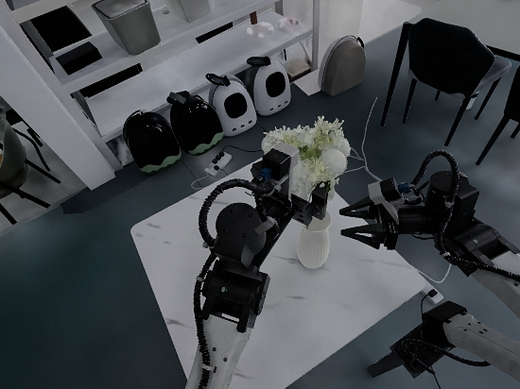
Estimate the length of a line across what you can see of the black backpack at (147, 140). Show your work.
Real size ≈ 34.0 cm
Edge pixels: (129, 150), (171, 129)
Size in the image = sqrt((171 - 129)^2 + (150 - 129)^2) = 47 px
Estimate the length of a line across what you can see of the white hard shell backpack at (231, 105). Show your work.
Real size ≈ 49.0 cm
Edge pixels: (217, 75), (244, 131)
Size in the image = sqrt((244 - 217)^2 + (131 - 75)^2) = 62 px
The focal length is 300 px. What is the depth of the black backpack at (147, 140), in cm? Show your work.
Depth = focal length * real size / size in the image = 300 * 34.0 / 47 = 217.0 cm
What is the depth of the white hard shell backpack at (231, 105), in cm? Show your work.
Depth = focal length * real size / size in the image = 300 * 49.0 / 62 = 237.1 cm
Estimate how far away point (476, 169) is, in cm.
189.7
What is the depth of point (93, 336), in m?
1.68
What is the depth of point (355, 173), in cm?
203.7
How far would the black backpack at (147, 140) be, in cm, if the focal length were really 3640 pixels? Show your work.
Depth = focal length * real size / size in the image = 3640 * 34.0 / 47 = 2633.2 cm
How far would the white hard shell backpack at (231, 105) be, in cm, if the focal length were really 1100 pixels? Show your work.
Depth = focal length * real size / size in the image = 1100 * 49.0 / 62 = 869.4 cm
